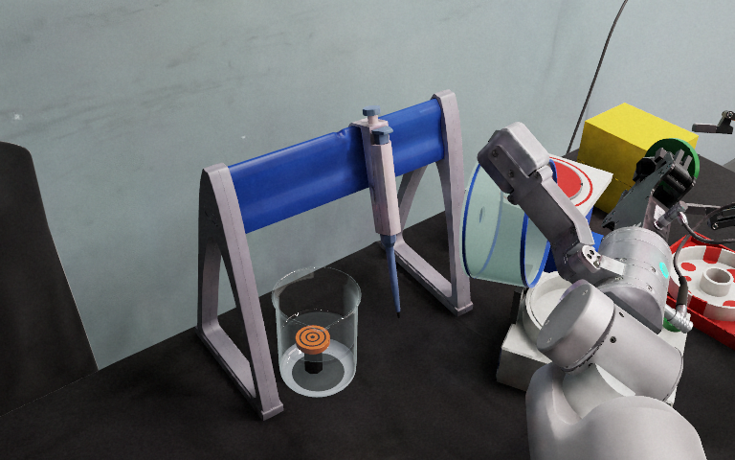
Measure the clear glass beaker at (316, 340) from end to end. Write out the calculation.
Physical size ~ 14.2 cm
Opposite edges: (316, 266), (316, 396)
Size in the image = 396 - 266 = 130 px
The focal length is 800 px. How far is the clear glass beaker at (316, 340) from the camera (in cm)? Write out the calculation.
Depth = focal length * physical size / size in the image = 800 * 14.2 / 130 = 87.4 cm
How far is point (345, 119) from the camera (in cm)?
137.2
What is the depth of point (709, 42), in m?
2.10
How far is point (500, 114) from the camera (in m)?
1.66
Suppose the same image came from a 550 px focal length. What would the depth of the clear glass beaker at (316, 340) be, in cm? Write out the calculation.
Depth = focal length * physical size / size in the image = 550 * 14.2 / 130 = 60.1 cm
